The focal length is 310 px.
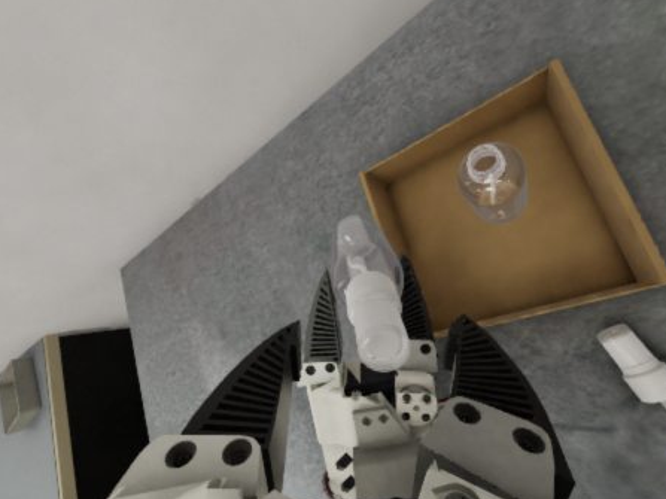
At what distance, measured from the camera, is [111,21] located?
237 millimetres

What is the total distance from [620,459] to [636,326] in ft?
0.299

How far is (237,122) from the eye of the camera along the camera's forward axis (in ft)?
1.198

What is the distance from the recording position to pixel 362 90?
13.38 inches

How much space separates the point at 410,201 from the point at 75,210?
1.385 ft

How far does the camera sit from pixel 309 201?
36.7cm

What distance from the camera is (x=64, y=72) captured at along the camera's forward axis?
0.256 metres

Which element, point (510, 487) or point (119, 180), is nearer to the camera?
point (510, 487)

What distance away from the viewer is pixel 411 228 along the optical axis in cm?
29.6

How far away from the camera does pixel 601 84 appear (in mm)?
234

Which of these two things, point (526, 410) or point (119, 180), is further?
point (119, 180)

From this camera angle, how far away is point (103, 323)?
88.8 centimetres

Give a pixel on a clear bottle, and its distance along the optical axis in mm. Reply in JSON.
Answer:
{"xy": [499, 201], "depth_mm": 185}

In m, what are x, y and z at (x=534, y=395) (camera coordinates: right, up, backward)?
(0.048, -0.035, -0.074)

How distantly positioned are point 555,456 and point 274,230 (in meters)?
0.359

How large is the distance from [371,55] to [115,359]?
1.034 meters

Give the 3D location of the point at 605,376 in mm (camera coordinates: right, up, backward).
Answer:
(190, -89, -216)

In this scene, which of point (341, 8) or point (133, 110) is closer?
point (341, 8)
